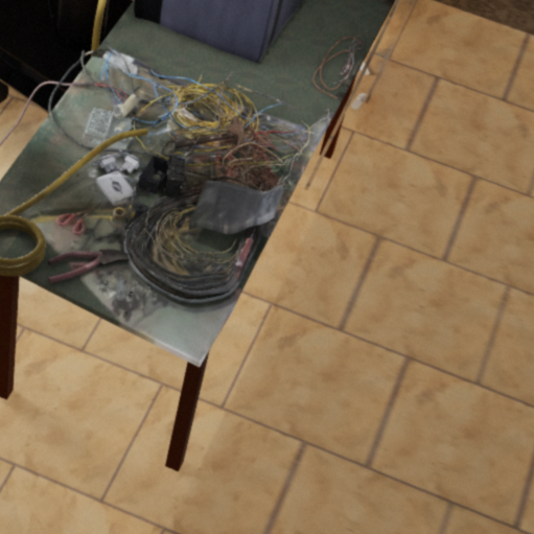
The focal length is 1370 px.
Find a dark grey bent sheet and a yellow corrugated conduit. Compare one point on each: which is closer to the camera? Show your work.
Dark grey bent sheet: at (219, 210), depth ≈ 381.2 cm
Yellow corrugated conduit: at (101, 9), depth ≈ 431.4 cm
Comparison: 381.2 < 431.4
Answer: dark grey bent sheet
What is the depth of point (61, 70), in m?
4.658
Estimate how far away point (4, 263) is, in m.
3.605
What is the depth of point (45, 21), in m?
4.813
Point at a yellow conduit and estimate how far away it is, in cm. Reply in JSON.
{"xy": [29, 259], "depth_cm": 362.1}
